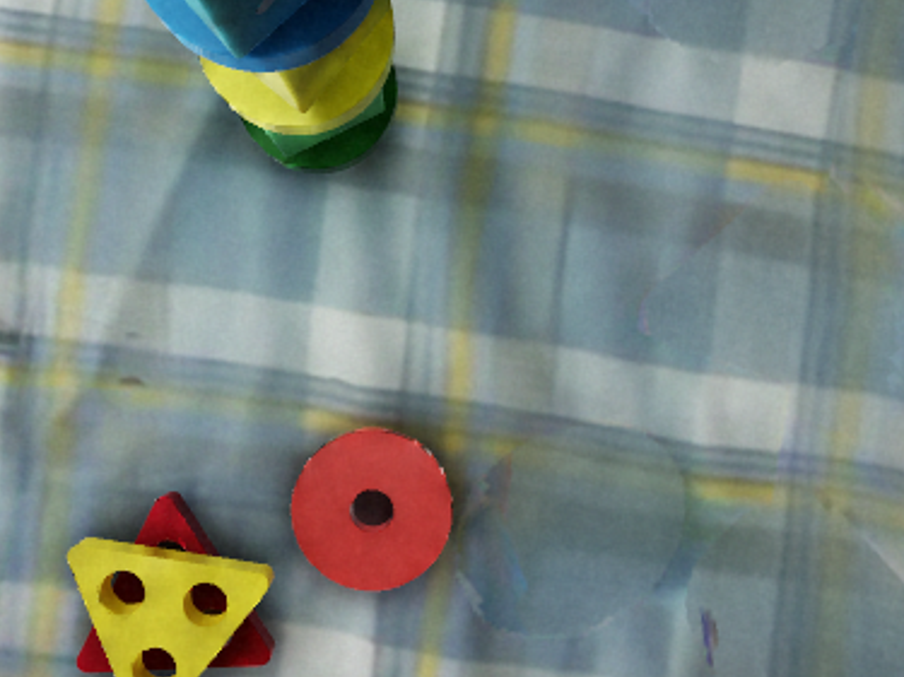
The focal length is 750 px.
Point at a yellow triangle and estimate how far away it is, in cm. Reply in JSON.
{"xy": [126, 632], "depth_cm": 19.6}
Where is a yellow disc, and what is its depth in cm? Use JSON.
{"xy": [377, 49], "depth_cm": 16.4}
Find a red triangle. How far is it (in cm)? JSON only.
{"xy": [189, 536], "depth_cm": 20.4}
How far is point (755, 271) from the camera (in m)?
0.210
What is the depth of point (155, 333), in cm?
21.1
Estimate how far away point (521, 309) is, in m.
0.211
